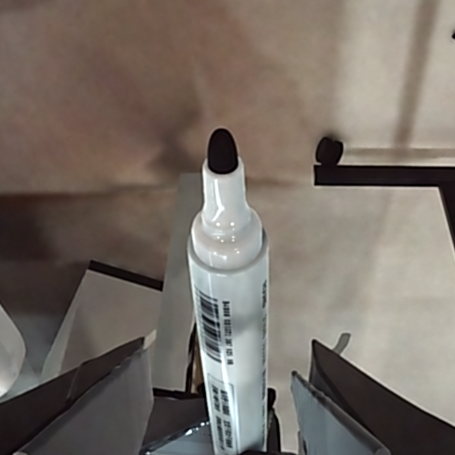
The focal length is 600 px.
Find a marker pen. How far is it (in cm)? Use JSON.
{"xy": [222, 251], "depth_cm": 10.2}
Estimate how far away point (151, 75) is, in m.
1.102
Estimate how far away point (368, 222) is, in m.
1.376
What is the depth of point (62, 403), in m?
0.090
